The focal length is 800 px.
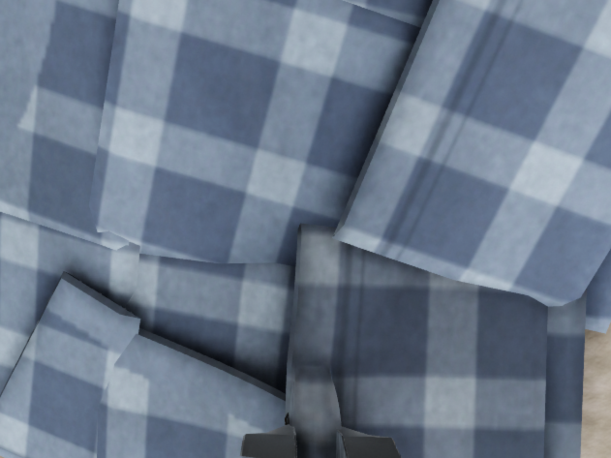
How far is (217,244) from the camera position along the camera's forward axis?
23.6 centimetres

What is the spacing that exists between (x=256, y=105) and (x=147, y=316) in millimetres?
78

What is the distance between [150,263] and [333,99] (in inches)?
3.06

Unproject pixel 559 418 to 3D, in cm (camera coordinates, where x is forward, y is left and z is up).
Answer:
(22.8, -7.2, -5.4)

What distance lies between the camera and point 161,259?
24.2 cm

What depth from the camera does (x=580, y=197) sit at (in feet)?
0.69

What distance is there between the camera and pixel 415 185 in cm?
21.2

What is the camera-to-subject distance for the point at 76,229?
0.794 ft

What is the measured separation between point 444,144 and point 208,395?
0.10 m

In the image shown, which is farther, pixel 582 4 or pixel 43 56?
pixel 43 56

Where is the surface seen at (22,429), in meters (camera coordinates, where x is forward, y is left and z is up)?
(0.270, 0.096, -0.068)

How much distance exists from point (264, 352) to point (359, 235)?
50 millimetres

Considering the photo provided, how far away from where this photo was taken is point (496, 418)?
0.23m

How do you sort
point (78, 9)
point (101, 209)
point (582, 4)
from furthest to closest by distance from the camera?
point (101, 209) > point (78, 9) > point (582, 4)

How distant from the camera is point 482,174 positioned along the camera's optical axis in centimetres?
21.0

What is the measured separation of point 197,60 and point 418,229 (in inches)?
2.94

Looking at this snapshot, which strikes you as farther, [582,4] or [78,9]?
[78,9]

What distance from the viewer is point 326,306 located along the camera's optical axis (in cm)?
22.7

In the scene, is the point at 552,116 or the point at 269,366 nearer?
the point at 552,116

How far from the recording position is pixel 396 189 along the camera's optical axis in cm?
21.3

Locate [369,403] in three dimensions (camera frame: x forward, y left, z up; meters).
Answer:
(0.227, -0.018, -0.049)

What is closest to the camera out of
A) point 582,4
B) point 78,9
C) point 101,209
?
point 582,4

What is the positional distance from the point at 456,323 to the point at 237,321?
6.5 cm
